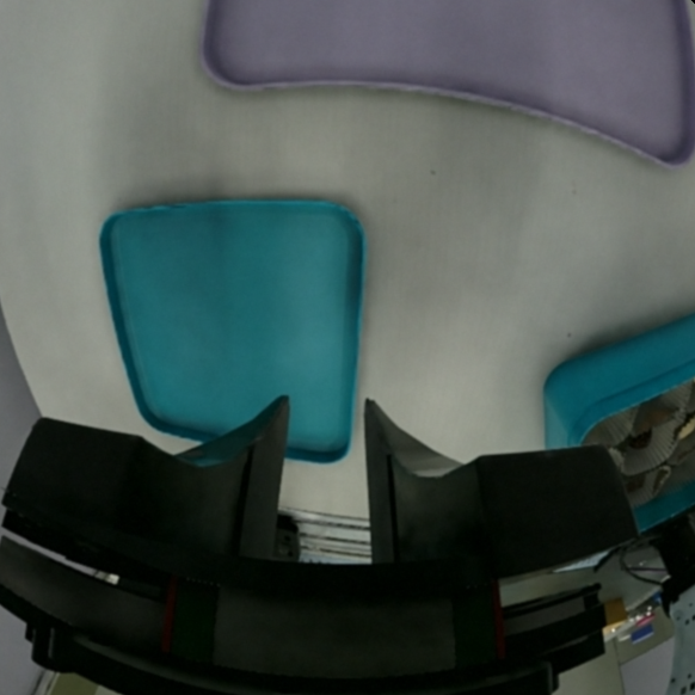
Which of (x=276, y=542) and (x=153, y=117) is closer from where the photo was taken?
(x=153, y=117)

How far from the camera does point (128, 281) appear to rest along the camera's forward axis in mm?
209

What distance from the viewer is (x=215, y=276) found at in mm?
201

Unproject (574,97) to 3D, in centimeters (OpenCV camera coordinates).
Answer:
(12.7, -13.9, 12.2)

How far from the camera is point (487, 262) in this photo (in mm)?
178

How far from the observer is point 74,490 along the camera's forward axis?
2.8cm

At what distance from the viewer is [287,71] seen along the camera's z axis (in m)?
0.138

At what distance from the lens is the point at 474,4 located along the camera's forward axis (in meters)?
0.106

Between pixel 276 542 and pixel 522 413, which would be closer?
pixel 522 413

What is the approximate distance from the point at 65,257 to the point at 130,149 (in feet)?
0.376

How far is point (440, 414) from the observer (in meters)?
0.230

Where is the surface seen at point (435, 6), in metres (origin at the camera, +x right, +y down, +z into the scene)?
(0.047, -0.181, 0.111)

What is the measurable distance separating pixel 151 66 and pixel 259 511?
0.253 metres

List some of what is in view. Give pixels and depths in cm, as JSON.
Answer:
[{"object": "teal tray", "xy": [240, 306], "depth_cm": 20.9}, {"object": "teal box", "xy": [600, 397], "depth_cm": 15.7}]

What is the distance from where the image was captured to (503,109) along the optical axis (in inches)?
5.40

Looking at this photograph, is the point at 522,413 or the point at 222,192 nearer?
the point at 222,192

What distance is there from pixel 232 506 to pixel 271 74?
198mm

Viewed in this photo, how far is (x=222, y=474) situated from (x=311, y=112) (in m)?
0.176
